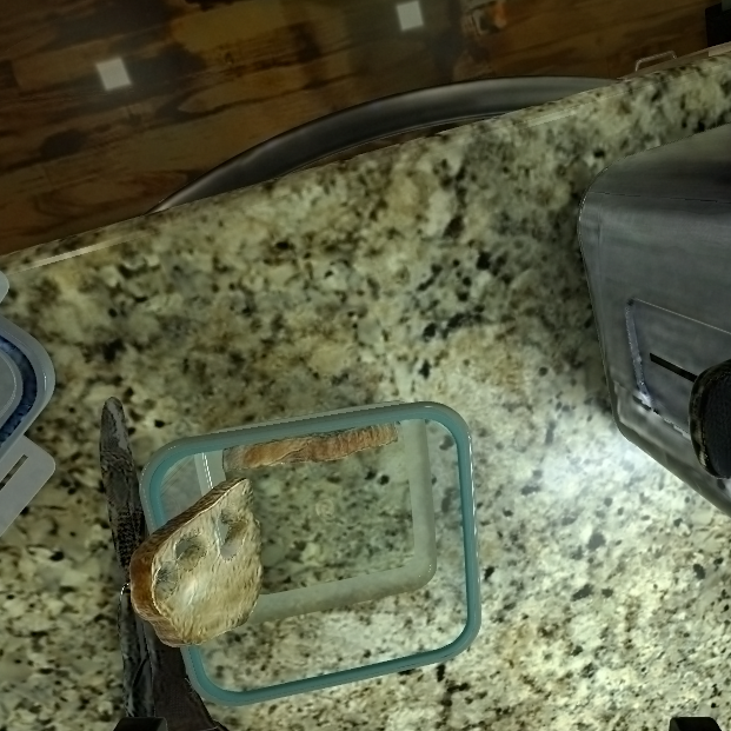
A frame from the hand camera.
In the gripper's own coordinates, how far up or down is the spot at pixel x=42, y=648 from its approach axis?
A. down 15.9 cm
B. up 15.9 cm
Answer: A
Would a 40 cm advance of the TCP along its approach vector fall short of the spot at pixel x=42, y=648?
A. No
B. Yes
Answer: A
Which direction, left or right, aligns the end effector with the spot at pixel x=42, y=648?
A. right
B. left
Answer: B
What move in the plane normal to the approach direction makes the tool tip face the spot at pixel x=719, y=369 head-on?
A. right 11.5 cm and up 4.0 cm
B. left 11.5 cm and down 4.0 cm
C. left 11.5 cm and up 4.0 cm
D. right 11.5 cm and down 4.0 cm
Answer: A
